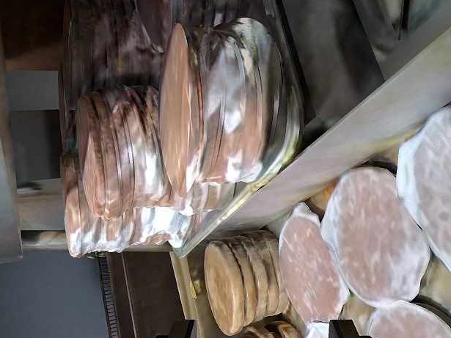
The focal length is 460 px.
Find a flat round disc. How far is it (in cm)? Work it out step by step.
Pixel: (361, 206)
Edge pixels: (340, 173), (404, 300)
Span in the image = √((404 - 340)² + (300 - 173)²) = 142 px
Physical span ≈ 11.0 cm
Depth = focal length · physical span / span in the image = 460 · 11.0 / 142 = 35.6 cm
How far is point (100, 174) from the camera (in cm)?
34.2
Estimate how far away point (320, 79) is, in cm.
29.9
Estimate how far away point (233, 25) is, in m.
0.299
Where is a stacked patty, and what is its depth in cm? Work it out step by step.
Pixel: (232, 319)
Edge pixels: (217, 241), (232, 334)
Span in the image = √((232 - 217)² + (334 - 241)²) = 94 px
Physical span ≈ 10.0 cm
Depth = focal length · physical span / span in the image = 460 · 10.0 / 94 = 48.9 cm
